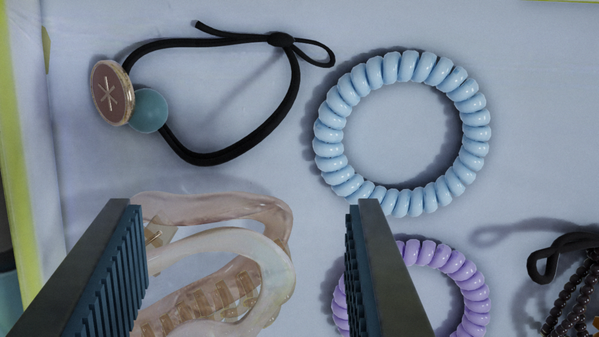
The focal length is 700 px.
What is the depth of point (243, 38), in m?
0.215
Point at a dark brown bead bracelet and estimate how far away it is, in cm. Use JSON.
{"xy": [561, 248], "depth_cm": 22.3}
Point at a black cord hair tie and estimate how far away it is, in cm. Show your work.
Position in the image: (120, 100)
Endpoints: (198, 38), (244, 152)
Span in pixels = √((244 − 198)² + (152 − 38)²) = 123 px
Real span ≈ 3.9 cm
Depth = focal length × real span ÷ span in pixels = 700 × 3.9 ÷ 123 = 22.2 cm
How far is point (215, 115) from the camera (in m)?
0.228
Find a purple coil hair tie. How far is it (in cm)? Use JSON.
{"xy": [477, 288], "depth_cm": 23.9}
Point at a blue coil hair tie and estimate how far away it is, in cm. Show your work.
Position in the image: (403, 202)
Endpoints: (320, 105), (483, 158)
Span in pixels = √((483 − 320)² + (158 − 105)²) = 171 px
Real span ≈ 5.6 cm
Depth = focal length × real span ÷ span in pixels = 700 × 5.6 ÷ 171 = 22.9 cm
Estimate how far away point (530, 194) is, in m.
0.234
